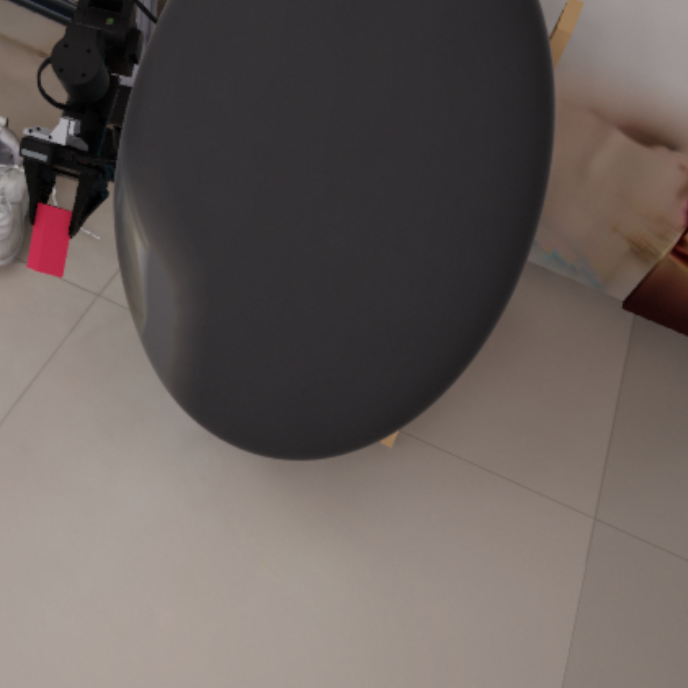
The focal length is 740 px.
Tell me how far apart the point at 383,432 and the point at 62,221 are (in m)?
0.479

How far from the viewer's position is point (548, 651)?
94.9 centimetres

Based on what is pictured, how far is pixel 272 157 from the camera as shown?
768mm

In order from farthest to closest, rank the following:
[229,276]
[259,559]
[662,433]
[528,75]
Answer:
[662,433], [259,559], [229,276], [528,75]

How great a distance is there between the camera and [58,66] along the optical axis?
0.846m

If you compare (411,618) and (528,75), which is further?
(411,618)

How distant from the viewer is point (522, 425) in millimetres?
1150

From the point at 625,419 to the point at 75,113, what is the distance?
912 mm

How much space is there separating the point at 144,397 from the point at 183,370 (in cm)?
18.4

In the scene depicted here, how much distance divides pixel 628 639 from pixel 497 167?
25.28 inches

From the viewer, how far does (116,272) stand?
1.143m

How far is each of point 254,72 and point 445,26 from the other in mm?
185

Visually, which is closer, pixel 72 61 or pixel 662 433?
pixel 72 61

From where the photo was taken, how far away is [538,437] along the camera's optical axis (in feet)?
3.754

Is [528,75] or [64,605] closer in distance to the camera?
[528,75]

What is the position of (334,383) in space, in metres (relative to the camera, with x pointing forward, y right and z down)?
(0.832, -0.013, 0.045)

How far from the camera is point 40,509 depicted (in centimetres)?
89.6

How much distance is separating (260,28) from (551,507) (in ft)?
2.415

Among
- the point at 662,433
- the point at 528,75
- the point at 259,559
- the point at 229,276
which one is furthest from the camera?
the point at 662,433

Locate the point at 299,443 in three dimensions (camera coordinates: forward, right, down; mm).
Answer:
(882, -54, 120)

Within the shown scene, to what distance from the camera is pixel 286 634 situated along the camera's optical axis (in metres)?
0.880

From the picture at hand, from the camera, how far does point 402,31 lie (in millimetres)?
722

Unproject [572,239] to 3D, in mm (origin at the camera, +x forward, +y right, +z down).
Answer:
(1304, 376, -170)
